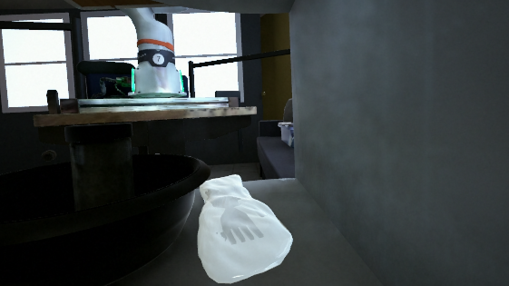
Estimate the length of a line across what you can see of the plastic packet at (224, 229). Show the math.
Actual size ~ 6.6 cm
Opposite edges: (197, 240), (272, 212)
Apparent size = sqrt((272 - 197)**2 + (240 - 212)**2) = 80 px
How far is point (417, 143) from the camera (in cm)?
9.3
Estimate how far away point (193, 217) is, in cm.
21.4
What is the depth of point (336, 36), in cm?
16.7
